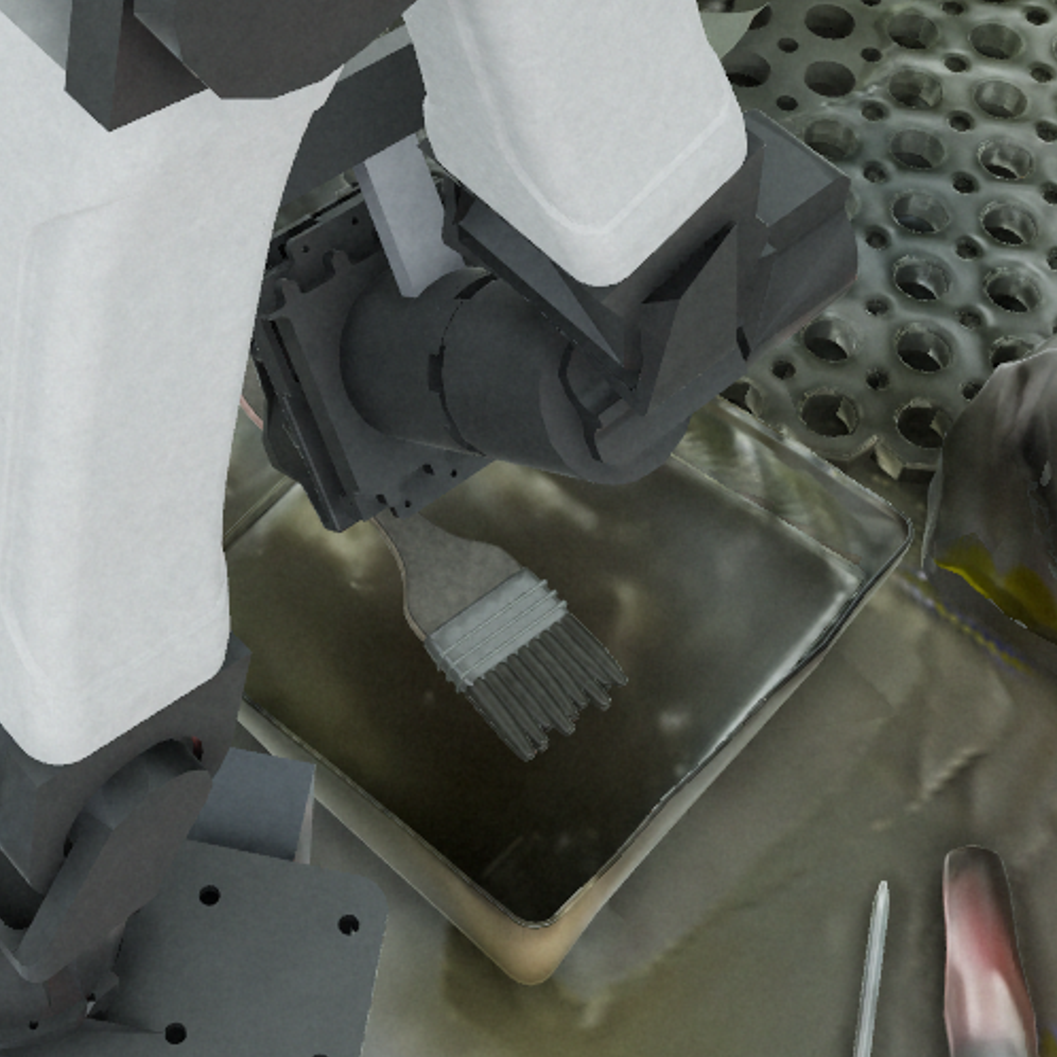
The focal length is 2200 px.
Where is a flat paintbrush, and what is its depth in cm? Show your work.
Position in the image: (491, 618)
Endpoints: (433, 659), (534, 573)
Apparent span = √((534 − 433)² + (659 − 573)²) = 133 px
Actual span ≈ 4.7 cm
Distance from the camera = focal length × actual span ÷ apparent span = 2200 × 4.7 ÷ 133 = 77.7 cm
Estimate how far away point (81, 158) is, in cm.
36.5
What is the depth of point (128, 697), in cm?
48.8
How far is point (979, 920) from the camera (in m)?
0.736
